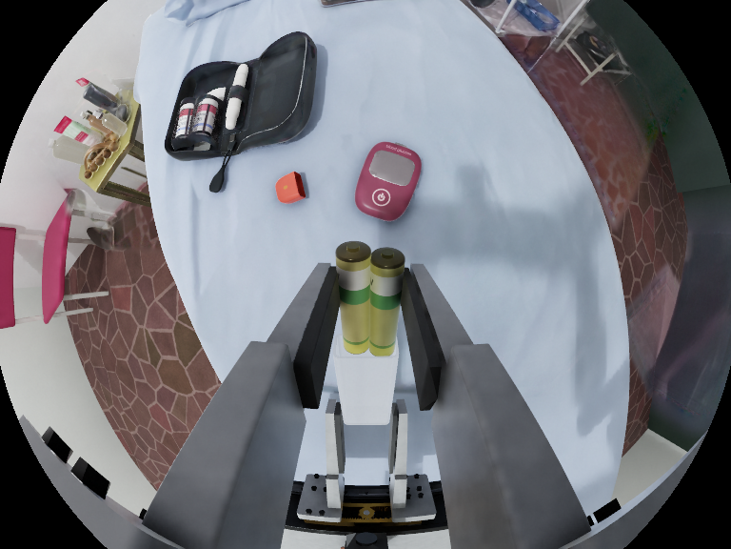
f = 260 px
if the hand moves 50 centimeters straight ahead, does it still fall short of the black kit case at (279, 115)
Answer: no
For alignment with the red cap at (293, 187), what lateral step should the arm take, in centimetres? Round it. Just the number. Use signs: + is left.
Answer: 7
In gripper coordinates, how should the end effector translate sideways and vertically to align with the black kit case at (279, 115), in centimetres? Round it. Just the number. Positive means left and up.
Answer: 10, 10
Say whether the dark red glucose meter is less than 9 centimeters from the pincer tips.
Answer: no
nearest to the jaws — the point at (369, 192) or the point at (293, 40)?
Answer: point at (369, 192)
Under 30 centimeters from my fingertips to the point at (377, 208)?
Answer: yes
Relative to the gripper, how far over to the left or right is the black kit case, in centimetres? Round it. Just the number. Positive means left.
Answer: 10
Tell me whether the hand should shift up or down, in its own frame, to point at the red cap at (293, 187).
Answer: up
